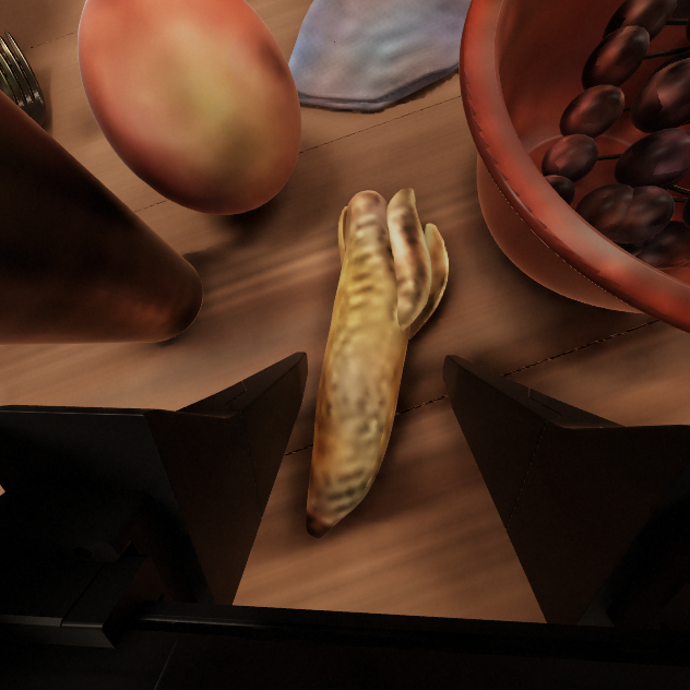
Let me know the depth of the yellow banana at 357,399. In inches, please.
Answer: 3.6 in or so.
Estimate the distance that separates the yellow banana at 357,399 and the metal fork at 13,82. In inches, please.
Answer: Somewhere around 11.4 in.
what is distance of the metal fork at 13,82 to the camera
In inches, please.
Answer: 6.0 in from the camera.
What's the length of the vector from the surface at 213,198 to the surface at 99,348? In inches, please.
Answer: approx 4.1 in
